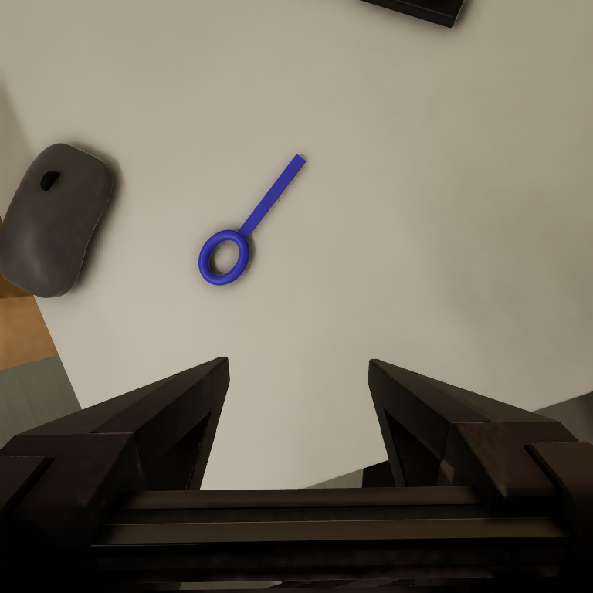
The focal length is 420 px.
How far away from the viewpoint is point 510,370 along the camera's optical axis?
0.276 metres

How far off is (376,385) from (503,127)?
0.206 meters

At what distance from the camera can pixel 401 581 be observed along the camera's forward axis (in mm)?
278

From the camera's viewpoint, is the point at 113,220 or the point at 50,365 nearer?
the point at 113,220

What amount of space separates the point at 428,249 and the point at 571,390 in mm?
129

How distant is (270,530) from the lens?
7.3 centimetres

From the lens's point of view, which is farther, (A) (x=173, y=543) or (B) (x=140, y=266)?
(B) (x=140, y=266)

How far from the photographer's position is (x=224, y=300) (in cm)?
31.1

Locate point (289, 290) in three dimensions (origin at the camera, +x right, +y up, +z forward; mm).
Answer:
(-5, 4, 301)

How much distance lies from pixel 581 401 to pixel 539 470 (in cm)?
106.2

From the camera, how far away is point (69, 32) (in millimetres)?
321

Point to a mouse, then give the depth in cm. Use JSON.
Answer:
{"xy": [47, 189], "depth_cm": 29.7}

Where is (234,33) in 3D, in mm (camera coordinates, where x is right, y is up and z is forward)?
(-44, 187, 297)

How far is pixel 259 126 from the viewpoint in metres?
0.298

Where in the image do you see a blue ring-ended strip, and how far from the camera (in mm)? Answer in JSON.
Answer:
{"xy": [232, 234], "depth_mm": 298}

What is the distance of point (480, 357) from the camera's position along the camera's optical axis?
279 millimetres

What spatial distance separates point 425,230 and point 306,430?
165 mm

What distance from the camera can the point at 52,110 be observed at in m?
0.329

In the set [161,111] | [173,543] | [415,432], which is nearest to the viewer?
[173,543]
